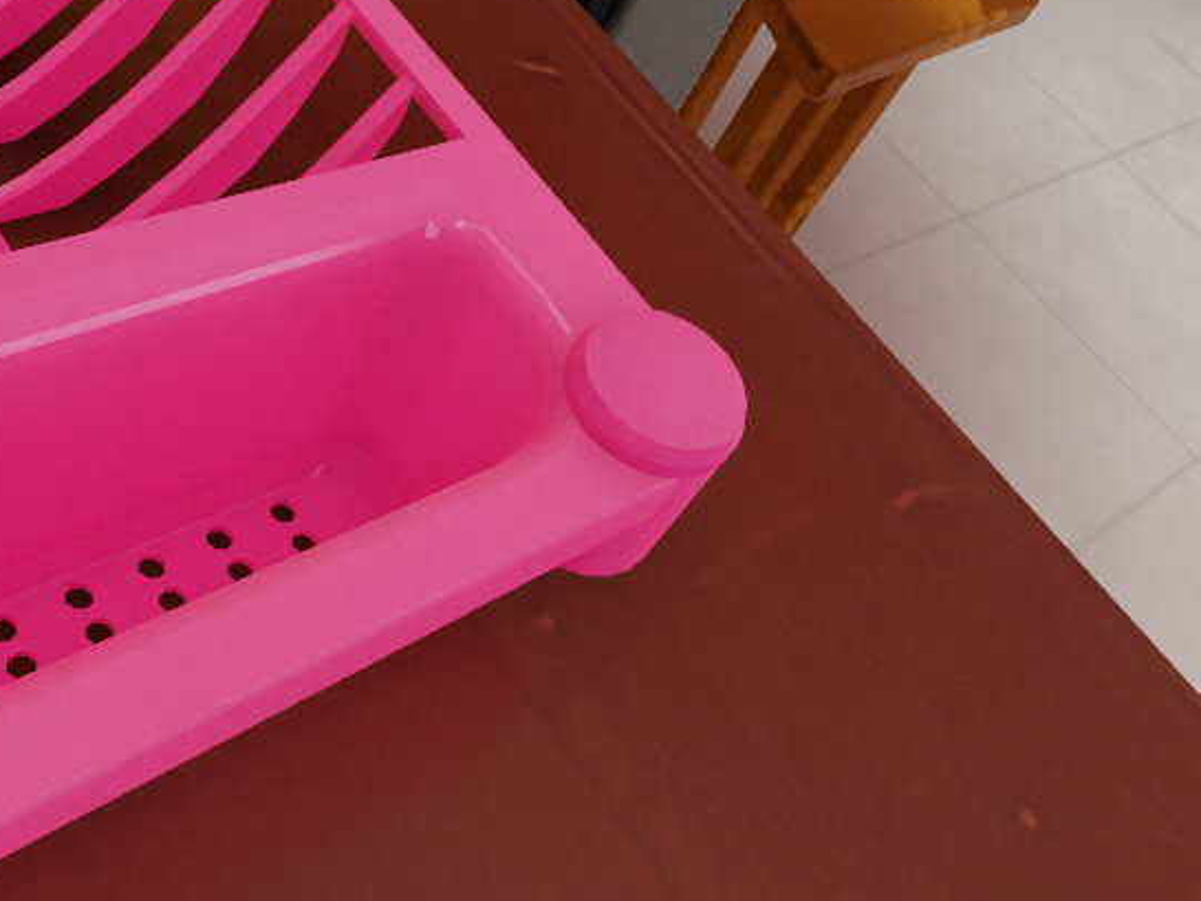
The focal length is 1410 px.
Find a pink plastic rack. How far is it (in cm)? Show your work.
Location: (629, 371)
Endpoints: (573, 343), (738, 442)
Size in the image = sqrt((738 - 573)**2 + (442 - 343)**2) = 192 px
Physical size ~ 2.9 cm
Distance from the camera = focal length * physical size / size in the image = 1410 * 2.9 / 192 = 21.3 cm
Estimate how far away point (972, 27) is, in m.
1.134
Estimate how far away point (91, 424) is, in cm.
20.9
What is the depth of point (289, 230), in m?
0.215
